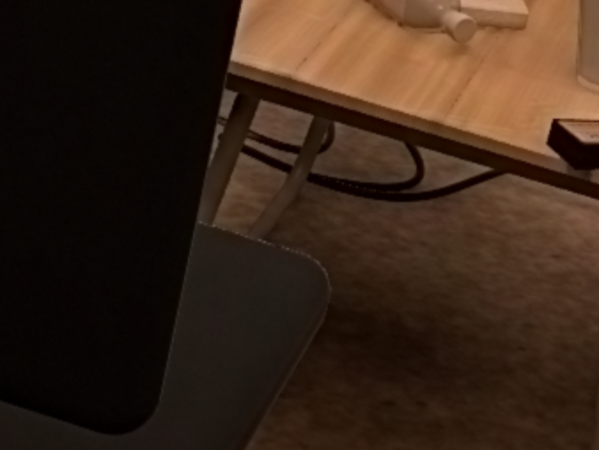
Q: i need the depth for pixel (218, 328)
Round it.
A: Roughly 1.4m from the viewpoint.
Q: Distance of pixel (77, 186) from camera < 1.3m? Yes or no?
A: yes
Q: At what distance from the camera does pixel (594, 128) appear? Round it.
A: Looks like 1.9m.
Q: Of the two, pixel (419, 335) and pixel (15, 417), which one is farther back?
A: Farther: pixel (419, 335)
Q: What's the depth of pixel (399, 15) in this frame? Round it.
A: Estimated at 2.1m.
Q: Estimate depth: pixel (440, 360). Round it.
A: About 2.4m from the camera.
Q: Judging from the image, how far is pixel (594, 128) from pixel (440, 360)? Round it.
A: roughly 0.6m
